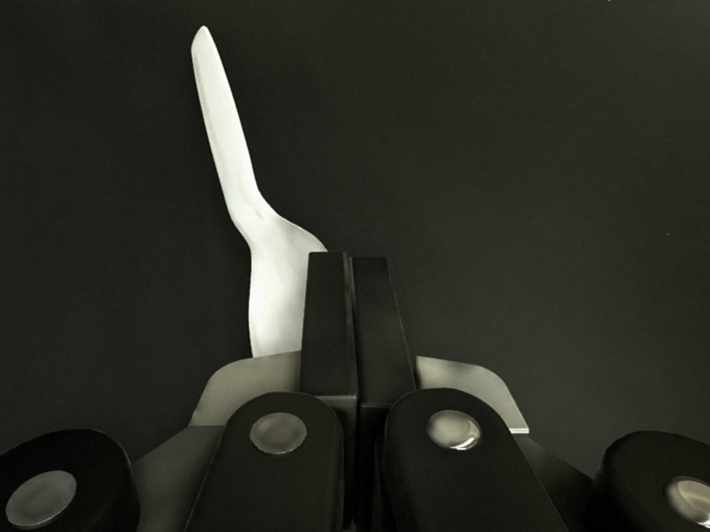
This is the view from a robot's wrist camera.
How far does the white spoon seen at column 273, row 273 lie from the point of view of this shot?
a. 4.2 inches
b. 6.9 inches
c. 2.6 inches
d. 11.2 inches
Answer: a
Which has more distance from the camera: the point at column 249, row 349 or the point at column 400, row 213?
a. the point at column 249, row 349
b. the point at column 400, row 213
Answer: b
what depth is the point at column 195, row 360 at
a. 4.4 inches
b. 2.6 inches
Answer: a
Work out how far the point at column 528, row 105 is from the camera's viewpoint.
a. 2.8 inches
b. 1.3 inches
c. 6.1 inches
d. 13.3 inches
Answer: c
How much larger is the depth of the point at column 693, row 126 than that of the point at column 174, row 334?
a. 1.6 inches
b. 3.3 inches
c. 6.8 inches
d. 0.8 inches
Answer: a
Depth of the point at column 475, row 488 from the viewer?
a. 1.0 inches
b. 1.5 inches
Answer: b
